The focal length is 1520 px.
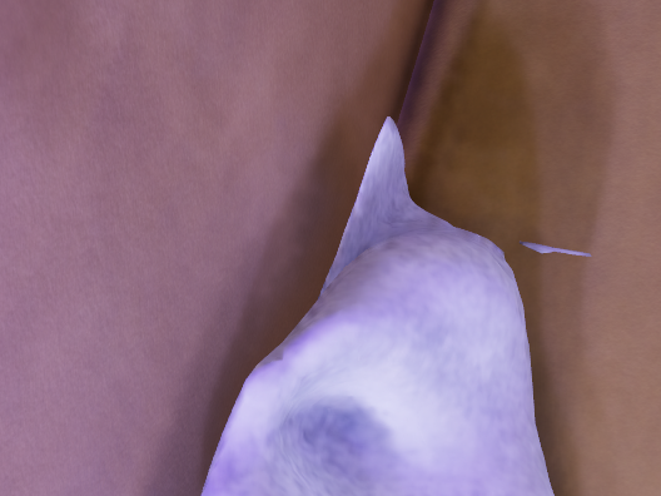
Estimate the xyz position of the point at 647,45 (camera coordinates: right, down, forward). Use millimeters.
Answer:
(106, -67, 512)

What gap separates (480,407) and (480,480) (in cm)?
1.9

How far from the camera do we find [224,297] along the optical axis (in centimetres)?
38.4

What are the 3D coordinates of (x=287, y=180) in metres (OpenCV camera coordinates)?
(-0.012, -0.019, 0.423)

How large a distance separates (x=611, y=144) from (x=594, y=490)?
12.2 centimetres

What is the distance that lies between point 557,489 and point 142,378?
0.490ft

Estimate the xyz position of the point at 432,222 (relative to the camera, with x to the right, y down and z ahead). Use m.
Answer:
(0.031, -0.008, 0.461)

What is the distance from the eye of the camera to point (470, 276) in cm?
39.5

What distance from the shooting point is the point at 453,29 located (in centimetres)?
54.2

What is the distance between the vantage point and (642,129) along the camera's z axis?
19.43 inches

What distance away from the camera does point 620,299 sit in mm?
461

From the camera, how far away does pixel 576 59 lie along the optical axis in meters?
0.52

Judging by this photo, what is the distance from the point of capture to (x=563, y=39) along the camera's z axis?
0.52 metres

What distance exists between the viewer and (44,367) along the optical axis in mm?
283

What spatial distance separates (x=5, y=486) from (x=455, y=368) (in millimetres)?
149

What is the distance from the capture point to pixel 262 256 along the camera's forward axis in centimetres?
41.1
